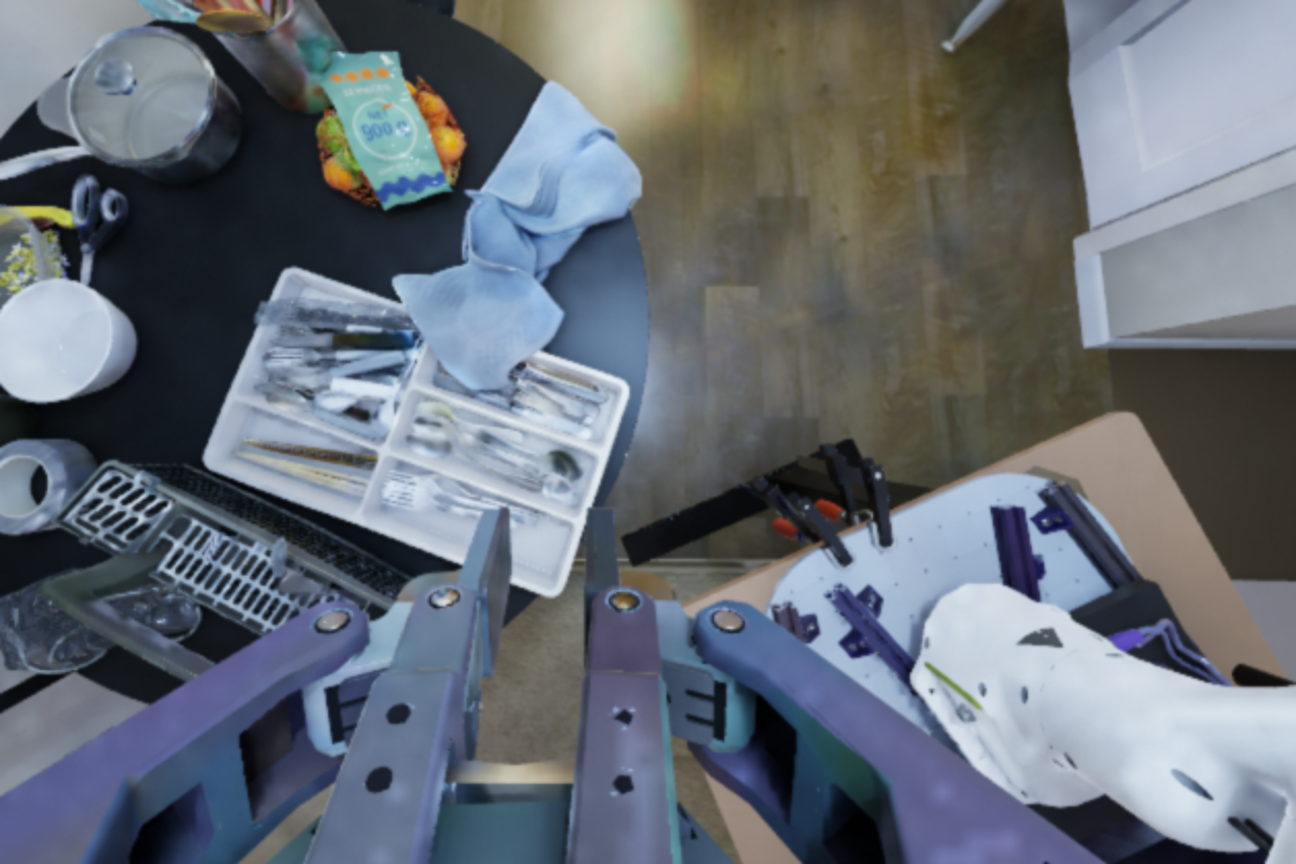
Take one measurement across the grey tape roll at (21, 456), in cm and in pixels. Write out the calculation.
True size ≈ 11.8 cm
Opposite edges: (37, 439), (37, 531)
Apparent size = 531 - 439 = 92 px
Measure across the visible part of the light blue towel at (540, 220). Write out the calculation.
True size ≈ 41.6 cm
Opposite edges: (435, 355), (612, 130)
Apparent size = √((612 - 435)² + (355 - 130)²) = 286 px
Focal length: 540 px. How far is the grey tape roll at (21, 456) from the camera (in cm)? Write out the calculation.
Distance from the camera = focal length × true size / apparent size = 540 × 11.8 / 92 = 69.3 cm
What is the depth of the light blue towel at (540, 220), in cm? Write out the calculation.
Distance from the camera = focal length × true size / apparent size = 540 × 41.6 / 286 = 78.5 cm
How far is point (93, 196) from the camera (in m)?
0.793
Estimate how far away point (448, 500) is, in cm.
73.6
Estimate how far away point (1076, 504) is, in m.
0.643
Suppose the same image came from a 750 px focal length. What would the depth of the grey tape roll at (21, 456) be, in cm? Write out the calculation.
Distance from the camera = focal length × true size / apparent size = 750 × 11.8 / 92 = 96.2 cm
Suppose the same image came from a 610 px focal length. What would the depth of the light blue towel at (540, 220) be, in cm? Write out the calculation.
Distance from the camera = focal length × true size / apparent size = 610 × 41.6 / 286 = 88.7 cm
